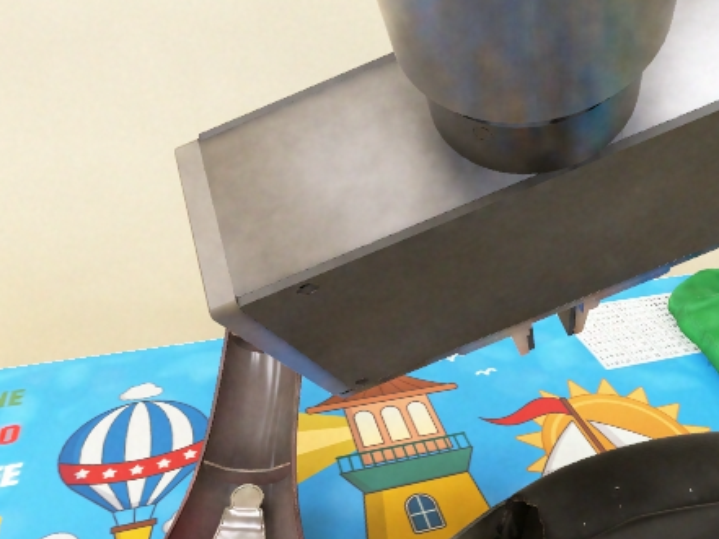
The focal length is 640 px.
What's the depth to the spot at (591,155)?
=> 116 mm
What's the depth to the spot at (129,56)?
=> 402 mm
What's the depth to the spot at (154,499)?
=> 301 mm
What's the depth to the spot at (132,512)?
=> 295 mm
What's the depth to the spot at (714,59)?
=> 116 mm
What's the depth to the spot at (564,359)?
=> 393 mm
